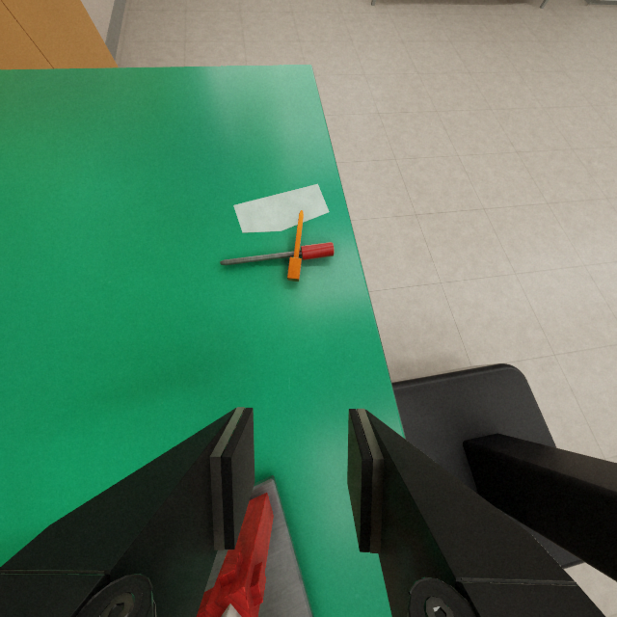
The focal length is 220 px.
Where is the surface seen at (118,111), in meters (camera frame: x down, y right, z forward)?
(-0.265, -0.256, 0.296)

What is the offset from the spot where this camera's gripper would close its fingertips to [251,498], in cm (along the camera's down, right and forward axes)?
(9.7, -4.0, 9.1)

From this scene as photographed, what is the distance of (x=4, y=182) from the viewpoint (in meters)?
0.25

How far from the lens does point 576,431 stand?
98.5cm

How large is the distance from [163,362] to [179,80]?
0.41 metres

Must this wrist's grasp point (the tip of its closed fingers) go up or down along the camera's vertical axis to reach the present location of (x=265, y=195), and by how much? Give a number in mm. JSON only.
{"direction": "up", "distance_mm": 184}

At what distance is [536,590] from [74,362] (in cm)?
29.2

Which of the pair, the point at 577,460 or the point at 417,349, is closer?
the point at 577,460

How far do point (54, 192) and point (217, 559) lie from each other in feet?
1.29

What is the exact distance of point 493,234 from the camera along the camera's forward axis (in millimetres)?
1303

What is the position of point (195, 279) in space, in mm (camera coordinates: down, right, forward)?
(-31, -118, 228)

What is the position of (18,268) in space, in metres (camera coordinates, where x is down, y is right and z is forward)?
(-0.040, -0.291, 0.221)

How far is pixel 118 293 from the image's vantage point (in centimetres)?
21.9

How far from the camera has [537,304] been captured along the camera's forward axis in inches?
46.26

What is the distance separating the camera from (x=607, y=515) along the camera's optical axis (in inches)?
15.20

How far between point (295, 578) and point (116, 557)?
0.20 metres

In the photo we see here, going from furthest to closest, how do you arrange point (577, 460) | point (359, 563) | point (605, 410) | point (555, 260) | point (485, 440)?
point (555, 260)
point (605, 410)
point (485, 440)
point (577, 460)
point (359, 563)

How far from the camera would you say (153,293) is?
0.725 feet

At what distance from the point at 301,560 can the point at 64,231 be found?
0.38 m

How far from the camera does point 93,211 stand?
24.6 cm

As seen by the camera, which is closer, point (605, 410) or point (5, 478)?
point (5, 478)

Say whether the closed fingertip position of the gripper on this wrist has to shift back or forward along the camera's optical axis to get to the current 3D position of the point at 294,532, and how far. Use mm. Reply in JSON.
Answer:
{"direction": "forward", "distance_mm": 95}

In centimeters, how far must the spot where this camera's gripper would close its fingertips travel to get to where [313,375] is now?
13.2

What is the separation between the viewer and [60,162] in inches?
10.41

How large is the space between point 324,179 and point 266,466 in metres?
0.32

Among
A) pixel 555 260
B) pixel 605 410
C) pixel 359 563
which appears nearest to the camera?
pixel 359 563
